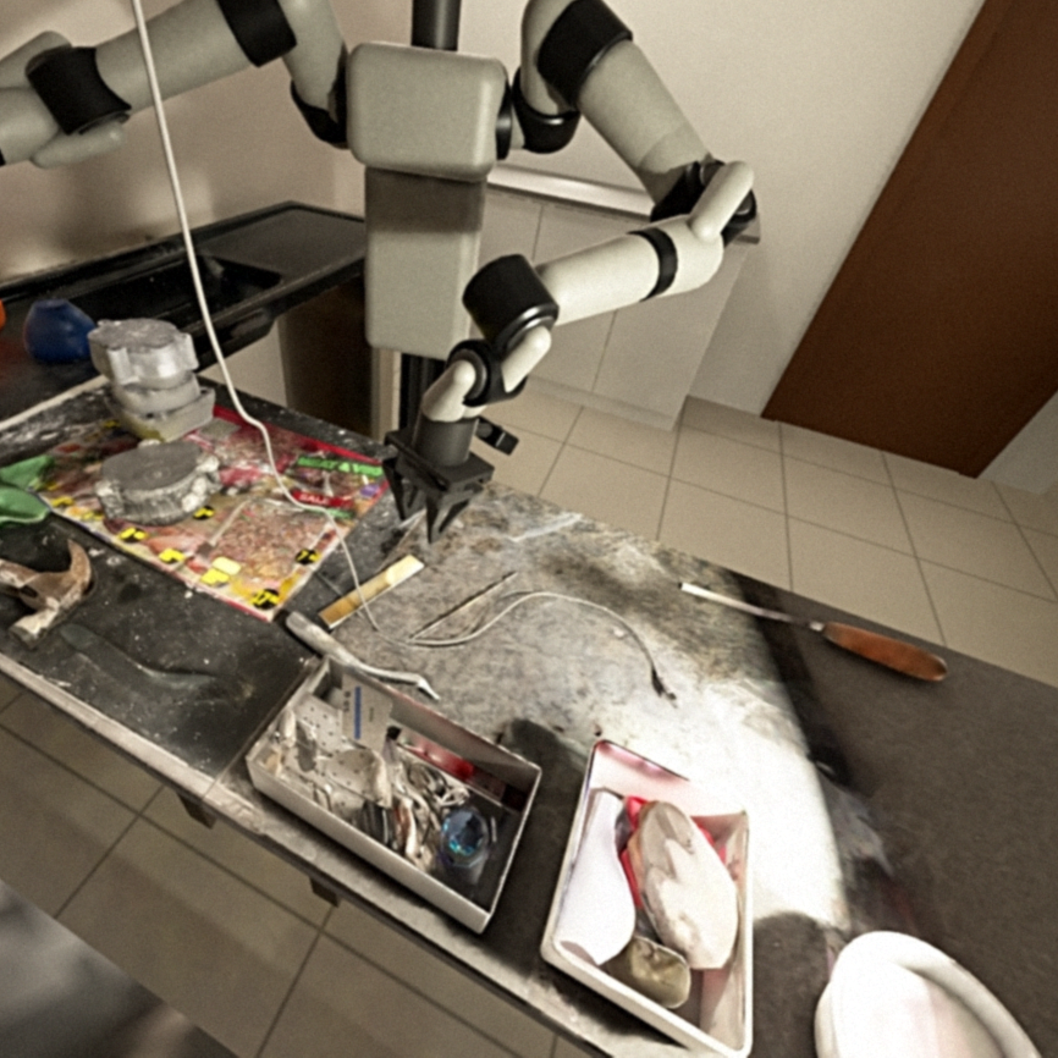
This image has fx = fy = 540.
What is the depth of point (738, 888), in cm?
38.0
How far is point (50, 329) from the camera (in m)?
0.940
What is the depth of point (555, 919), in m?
0.348
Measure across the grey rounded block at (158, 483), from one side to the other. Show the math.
True size: about 11.2 cm
Opposite edges: (139, 443), (178, 522)
Size in the image = sqrt((178 - 139)^2 + (522 - 443)^2) = 88 px
